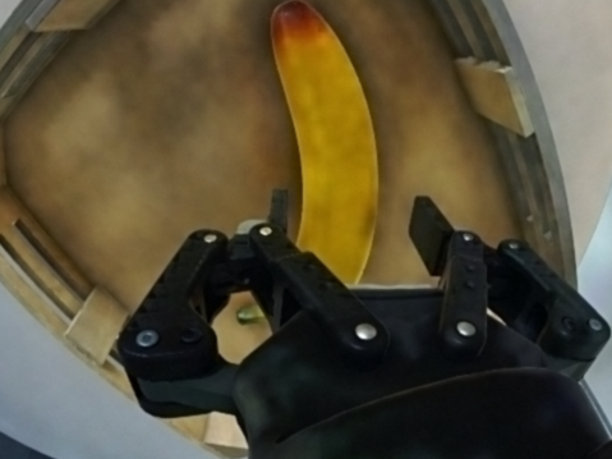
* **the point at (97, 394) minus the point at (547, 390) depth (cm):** 25
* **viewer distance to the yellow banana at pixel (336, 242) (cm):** 16
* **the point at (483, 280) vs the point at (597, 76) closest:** point at (483, 280)
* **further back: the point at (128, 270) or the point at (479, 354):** point at (128, 270)
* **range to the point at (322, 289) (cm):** 9
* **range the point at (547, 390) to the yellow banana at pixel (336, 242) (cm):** 12
